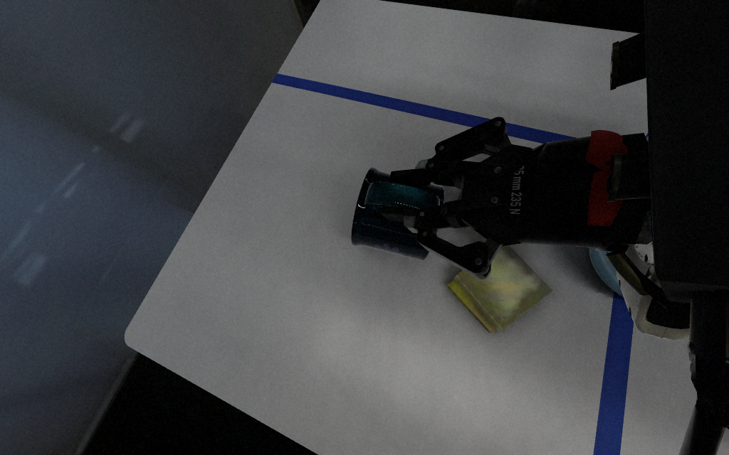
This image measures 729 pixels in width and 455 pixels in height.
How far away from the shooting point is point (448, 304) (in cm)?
31.5

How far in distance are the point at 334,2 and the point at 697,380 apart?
0.710 metres

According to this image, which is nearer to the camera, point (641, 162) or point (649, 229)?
point (641, 162)

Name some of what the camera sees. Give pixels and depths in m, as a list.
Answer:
- yellow-green square block (467, 301): 0.301 m

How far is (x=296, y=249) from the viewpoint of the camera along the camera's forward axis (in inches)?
14.21

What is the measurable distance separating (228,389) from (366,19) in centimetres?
68.8

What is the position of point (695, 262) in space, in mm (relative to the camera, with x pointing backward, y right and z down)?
(-66, 92, 10)

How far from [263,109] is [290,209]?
21.7 cm

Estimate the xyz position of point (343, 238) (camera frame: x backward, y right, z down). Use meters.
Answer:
(-0.358, -0.031, 0.017)

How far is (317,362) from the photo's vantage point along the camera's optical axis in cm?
31.3

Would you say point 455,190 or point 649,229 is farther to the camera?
point 455,190

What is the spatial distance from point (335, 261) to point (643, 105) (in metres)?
0.528

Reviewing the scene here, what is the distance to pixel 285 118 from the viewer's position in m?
0.437

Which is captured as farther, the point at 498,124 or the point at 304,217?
the point at 304,217

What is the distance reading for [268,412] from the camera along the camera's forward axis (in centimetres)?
30.2

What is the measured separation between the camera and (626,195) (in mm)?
93

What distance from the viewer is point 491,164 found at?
188mm

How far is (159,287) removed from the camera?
36.7 cm
